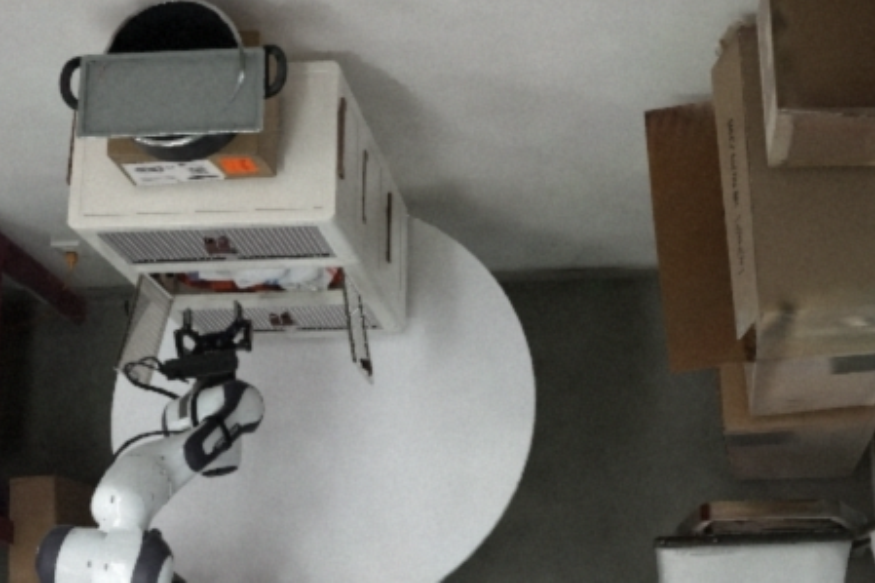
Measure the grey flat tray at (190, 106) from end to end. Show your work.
Real size ≈ 30.0 cm
Opposite edges: (78, 97), (262, 89)
Apparent size = √((262 - 78)² + (97 - 89)²) = 184 px
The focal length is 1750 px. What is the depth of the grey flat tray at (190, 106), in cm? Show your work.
Distance = focal length × real size / apparent size = 1750 × 30.0 / 184 = 285.3 cm
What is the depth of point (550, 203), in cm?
405.2
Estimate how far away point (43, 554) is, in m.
2.791
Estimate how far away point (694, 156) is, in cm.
334.6
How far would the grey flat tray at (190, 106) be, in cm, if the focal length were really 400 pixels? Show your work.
Distance = focal length × real size / apparent size = 400 × 30.0 / 184 = 65.2 cm
